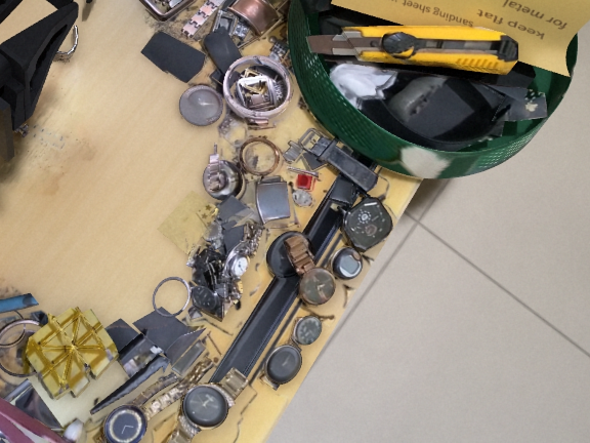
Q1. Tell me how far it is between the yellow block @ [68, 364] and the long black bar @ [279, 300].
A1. My estimate is 18.3 centimeters.

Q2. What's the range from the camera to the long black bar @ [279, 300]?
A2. 73.6 centimeters or so.

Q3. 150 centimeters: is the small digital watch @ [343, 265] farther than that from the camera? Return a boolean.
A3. false

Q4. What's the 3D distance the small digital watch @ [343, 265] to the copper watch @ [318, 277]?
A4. Straight line: 2.7 centimeters.

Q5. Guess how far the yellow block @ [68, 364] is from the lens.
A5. Maybe 66.7 centimeters.

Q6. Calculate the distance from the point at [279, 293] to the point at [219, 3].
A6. Somewhere around 28.3 centimeters.

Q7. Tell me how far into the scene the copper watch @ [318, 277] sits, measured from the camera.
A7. It's roughly 73.8 centimeters from the lens.

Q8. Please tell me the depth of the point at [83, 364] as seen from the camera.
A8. The point at [83, 364] sits about 66.9 centimeters away.

